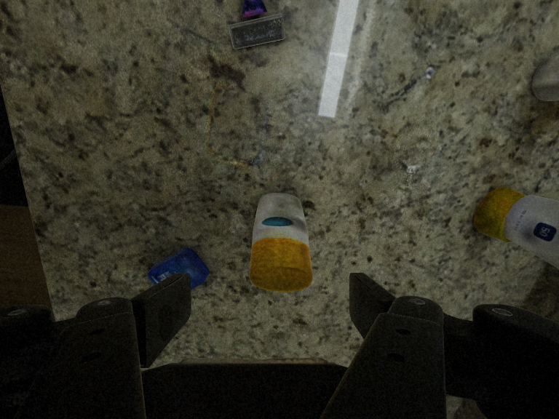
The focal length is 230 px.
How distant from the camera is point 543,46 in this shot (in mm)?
188

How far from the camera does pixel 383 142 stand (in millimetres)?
213

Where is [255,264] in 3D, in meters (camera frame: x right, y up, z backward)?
(-0.013, -0.030, -0.126)

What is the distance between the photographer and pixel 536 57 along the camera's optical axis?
7.52 inches

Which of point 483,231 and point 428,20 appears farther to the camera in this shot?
point 483,231

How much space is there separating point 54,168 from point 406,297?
0.298 meters

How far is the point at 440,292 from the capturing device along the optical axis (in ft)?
0.888

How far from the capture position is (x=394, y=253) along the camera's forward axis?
25.3 cm

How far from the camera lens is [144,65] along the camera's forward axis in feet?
0.629

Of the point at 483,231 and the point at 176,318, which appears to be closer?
the point at 176,318

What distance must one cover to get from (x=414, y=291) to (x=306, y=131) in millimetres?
218

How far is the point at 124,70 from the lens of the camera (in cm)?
19.3

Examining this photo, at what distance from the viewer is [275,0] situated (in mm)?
177

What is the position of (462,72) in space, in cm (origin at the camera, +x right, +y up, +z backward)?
(15.2, 11.4, -19.5)

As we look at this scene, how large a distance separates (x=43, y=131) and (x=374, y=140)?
29.6cm

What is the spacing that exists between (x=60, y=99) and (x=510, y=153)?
1.322 feet

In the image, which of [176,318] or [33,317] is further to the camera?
[176,318]
